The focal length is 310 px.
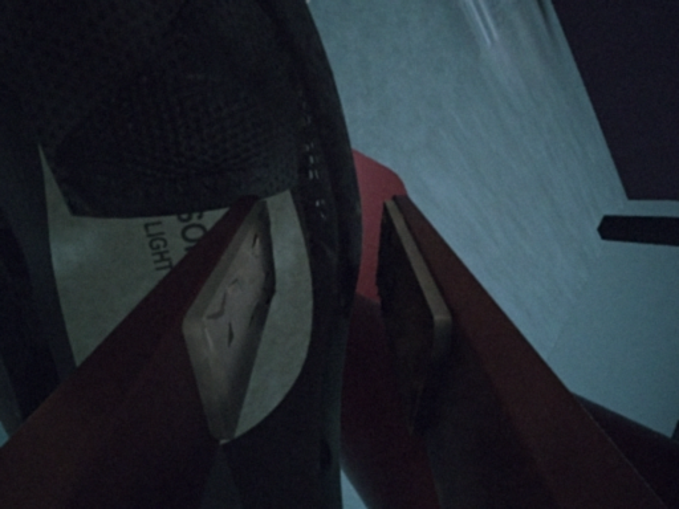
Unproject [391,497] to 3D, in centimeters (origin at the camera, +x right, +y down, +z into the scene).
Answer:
(2.6, 12.2, 15.6)

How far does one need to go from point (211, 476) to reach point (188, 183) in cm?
8.5

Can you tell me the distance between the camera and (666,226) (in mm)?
1305

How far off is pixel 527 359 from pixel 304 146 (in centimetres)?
8.8

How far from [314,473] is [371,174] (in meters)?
0.53

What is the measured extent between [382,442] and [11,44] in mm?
198

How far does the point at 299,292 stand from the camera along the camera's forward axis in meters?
0.12

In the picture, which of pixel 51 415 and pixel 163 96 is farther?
pixel 163 96

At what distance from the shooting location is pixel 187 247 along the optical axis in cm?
10.3

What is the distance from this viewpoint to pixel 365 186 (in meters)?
0.55

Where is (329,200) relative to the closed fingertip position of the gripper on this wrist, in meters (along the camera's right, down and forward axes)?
(0.000, -0.015, 0.026)

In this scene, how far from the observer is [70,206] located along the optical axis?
0.06 m

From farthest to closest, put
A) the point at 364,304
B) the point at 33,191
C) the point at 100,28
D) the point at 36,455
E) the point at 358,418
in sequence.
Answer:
the point at 364,304, the point at 358,418, the point at 33,191, the point at 100,28, the point at 36,455

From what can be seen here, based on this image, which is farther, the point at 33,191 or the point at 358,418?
the point at 358,418

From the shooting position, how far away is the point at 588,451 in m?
0.02

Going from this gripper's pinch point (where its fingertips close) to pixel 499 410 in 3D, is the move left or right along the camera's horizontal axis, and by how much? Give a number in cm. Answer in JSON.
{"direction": "right", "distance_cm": 1.6}

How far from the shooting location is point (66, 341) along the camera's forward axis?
0.271 ft

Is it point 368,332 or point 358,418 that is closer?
point 358,418

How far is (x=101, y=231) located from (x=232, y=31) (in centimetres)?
6.7

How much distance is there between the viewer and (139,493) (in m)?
0.03

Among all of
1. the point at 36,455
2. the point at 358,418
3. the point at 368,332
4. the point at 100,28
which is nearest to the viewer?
the point at 36,455

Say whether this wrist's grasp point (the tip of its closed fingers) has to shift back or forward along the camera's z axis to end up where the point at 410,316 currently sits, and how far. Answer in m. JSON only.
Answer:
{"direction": "back", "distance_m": 0.030}

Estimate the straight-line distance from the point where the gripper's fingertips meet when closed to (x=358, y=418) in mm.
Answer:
156

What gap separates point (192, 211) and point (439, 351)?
5.6cm

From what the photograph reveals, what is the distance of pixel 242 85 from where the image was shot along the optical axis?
6.7 centimetres

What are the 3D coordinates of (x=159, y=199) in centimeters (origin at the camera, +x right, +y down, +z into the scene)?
(-3.6, -1.1, 6.3)

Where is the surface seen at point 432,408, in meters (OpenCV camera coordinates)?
(0.012, 0.020, 0.040)
